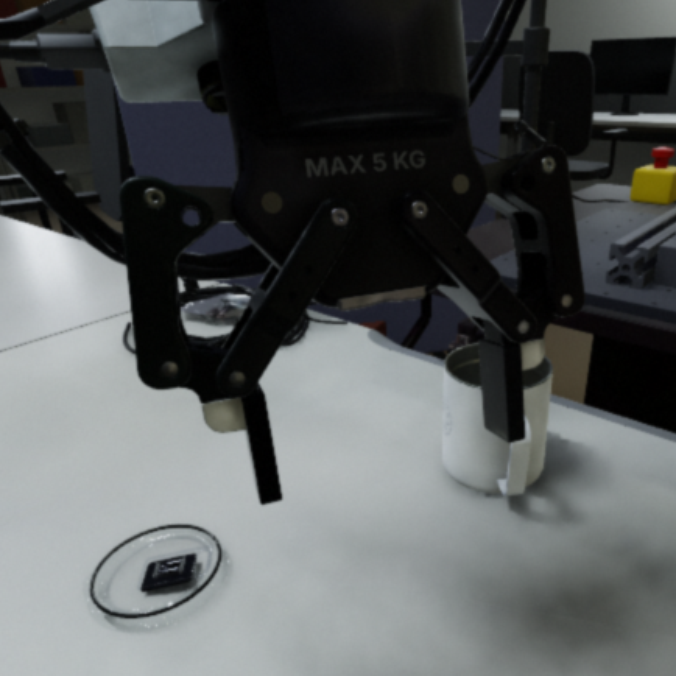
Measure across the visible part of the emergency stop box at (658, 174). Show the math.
True span ~ 9.9 cm
Endpoints: (654, 203), (663, 146)
Apparent span = sqrt((663 - 654)**2 + (203 - 146)**2) = 58 px
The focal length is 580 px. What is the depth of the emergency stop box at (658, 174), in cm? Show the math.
Depth = focal length * true span / apparent span = 580 * 9.9 / 58 = 99.0 cm
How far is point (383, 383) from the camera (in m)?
0.62
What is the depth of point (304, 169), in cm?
17.2
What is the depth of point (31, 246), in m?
1.14
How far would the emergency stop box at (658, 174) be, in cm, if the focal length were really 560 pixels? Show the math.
Depth = focal length * true span / apparent span = 560 * 9.9 / 58 = 95.6 cm
